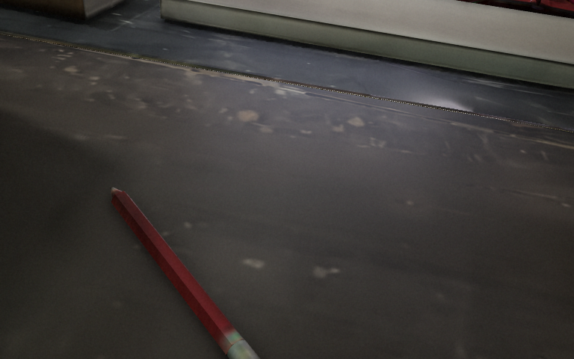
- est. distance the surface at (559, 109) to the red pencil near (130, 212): 301 millimeters
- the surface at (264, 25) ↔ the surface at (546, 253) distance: 274 millimeters
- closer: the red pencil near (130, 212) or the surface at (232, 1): The red pencil near (130, 212)
